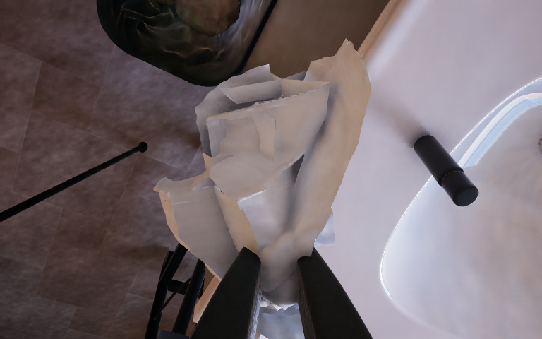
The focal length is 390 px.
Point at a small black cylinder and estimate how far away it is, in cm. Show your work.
Position in the image: (452, 185)
Opposite edges: (434, 179), (456, 162)
Apparent size = √((456 - 434)² + (179 - 162)²) = 28 px
Physical size ≈ 1.7 cm
Distance from the camera = focal length · physical size / apparent size = 390 · 1.7 / 28 = 23.7 cm
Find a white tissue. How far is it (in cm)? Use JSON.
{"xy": [265, 210], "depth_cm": 12.5}
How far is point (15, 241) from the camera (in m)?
1.320
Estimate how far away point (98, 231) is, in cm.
131.2
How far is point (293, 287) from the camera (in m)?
0.131
